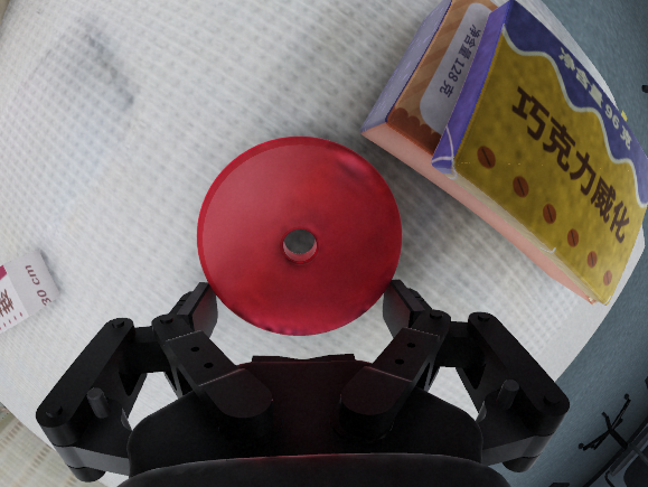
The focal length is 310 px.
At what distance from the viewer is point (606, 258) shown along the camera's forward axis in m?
0.119

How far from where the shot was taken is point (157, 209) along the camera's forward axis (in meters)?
0.165

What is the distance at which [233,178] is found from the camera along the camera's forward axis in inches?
4.81

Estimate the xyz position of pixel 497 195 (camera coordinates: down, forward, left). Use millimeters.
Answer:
(-17, 103, -66)

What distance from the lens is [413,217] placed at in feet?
0.586

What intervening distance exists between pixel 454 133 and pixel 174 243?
6.39 inches

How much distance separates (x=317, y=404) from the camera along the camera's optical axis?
0.222 feet

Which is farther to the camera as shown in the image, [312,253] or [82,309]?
[82,309]

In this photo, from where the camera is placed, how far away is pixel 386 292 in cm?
14.8

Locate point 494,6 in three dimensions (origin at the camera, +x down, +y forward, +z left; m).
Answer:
(-0.111, 0.100, -0.087)

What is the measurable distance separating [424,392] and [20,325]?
32.7 cm

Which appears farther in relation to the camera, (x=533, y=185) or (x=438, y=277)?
(x=438, y=277)

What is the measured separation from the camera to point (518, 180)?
102 mm

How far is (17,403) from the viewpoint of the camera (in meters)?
0.205

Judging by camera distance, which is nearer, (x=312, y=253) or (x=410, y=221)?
(x=312, y=253)

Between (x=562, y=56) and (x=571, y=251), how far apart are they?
0.089 m

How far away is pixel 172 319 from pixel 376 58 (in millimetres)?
167
